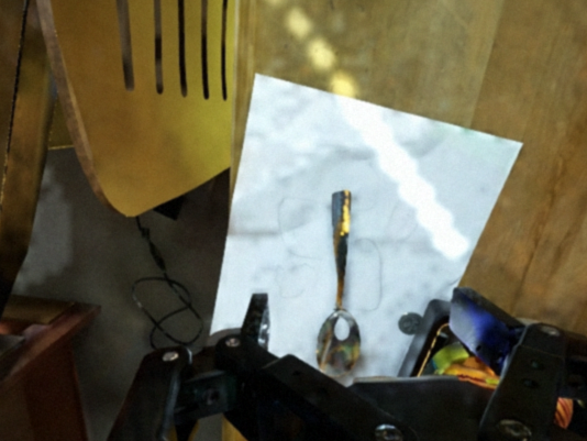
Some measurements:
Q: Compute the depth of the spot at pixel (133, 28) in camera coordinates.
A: 29.1 centimetres.
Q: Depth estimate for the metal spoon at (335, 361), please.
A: 32.7 centimetres.
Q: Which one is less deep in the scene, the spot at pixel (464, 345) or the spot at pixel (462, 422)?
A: The spot at pixel (462, 422).
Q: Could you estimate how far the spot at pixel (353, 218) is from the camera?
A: 29.2 centimetres.
